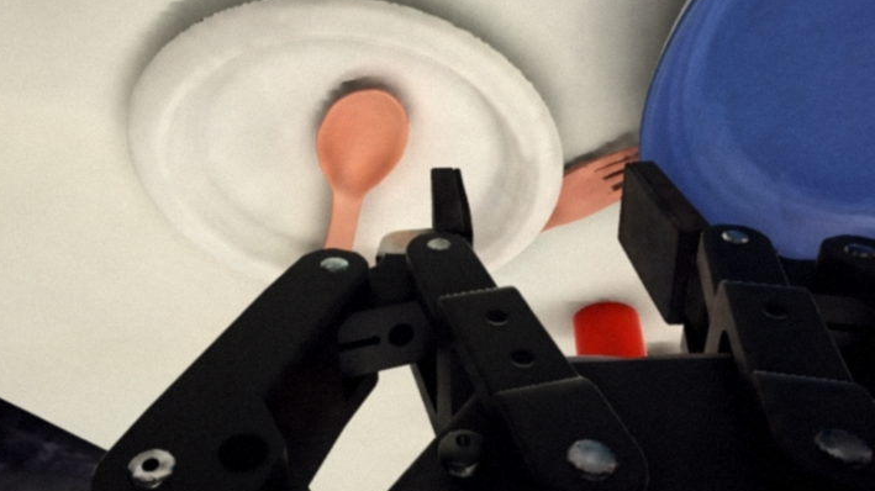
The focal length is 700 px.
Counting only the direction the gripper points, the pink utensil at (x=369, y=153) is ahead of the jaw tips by 11.4 cm.
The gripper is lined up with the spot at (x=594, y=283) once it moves 6.3 cm to the right and 12.3 cm down.
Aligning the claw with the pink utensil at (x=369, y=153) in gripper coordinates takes 5.0 cm to the left and 3.5 cm down.
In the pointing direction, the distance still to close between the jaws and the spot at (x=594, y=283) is 15.4 cm.
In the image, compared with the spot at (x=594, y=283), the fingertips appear higher.
